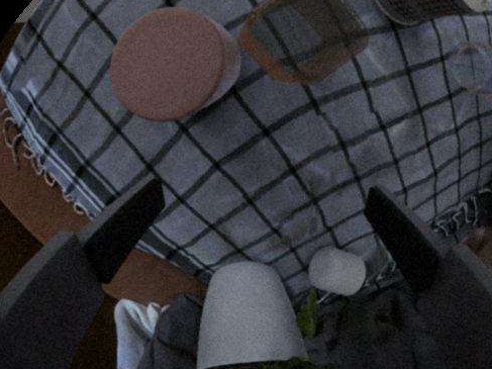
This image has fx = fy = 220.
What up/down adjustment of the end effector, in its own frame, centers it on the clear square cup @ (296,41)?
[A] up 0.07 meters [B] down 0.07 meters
A
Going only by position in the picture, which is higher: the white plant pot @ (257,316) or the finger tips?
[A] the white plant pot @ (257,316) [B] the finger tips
B
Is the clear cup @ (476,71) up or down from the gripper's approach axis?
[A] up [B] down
A
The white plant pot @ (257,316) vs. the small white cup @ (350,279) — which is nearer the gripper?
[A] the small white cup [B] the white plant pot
B
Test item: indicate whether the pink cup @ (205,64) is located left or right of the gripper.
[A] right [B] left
B
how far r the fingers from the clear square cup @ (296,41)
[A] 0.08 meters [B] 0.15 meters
A
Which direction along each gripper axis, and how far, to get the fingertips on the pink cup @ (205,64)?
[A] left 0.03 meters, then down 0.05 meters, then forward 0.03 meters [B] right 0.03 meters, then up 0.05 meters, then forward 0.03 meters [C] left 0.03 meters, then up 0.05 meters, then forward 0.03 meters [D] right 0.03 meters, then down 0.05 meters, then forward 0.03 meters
C
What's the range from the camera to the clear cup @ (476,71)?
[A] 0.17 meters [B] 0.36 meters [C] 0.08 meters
A
